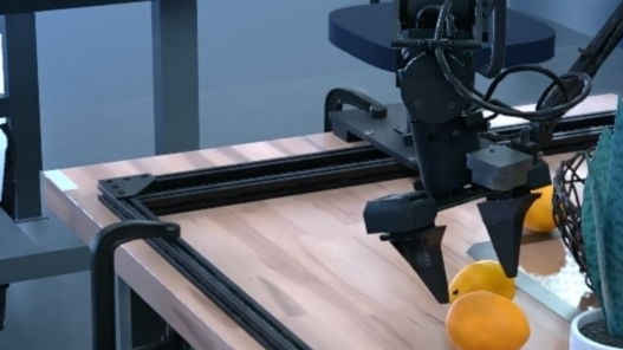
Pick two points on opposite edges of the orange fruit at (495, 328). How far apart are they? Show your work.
True size ≈ 7.5 cm
Edges: (448, 312), (528, 339)
Size in the image = √((528 − 448)² + (339 − 312)²) = 84 px
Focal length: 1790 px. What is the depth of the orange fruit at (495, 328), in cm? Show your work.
Depth = focal length × true size ÷ size in the image = 1790 × 7.5 ÷ 84 = 159.8 cm
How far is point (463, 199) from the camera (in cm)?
154.6
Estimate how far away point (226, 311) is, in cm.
164.3
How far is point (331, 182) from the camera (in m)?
1.98
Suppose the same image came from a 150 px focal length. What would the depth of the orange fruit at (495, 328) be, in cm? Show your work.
Depth = focal length × true size ÷ size in the image = 150 × 7.5 ÷ 84 = 13.4 cm
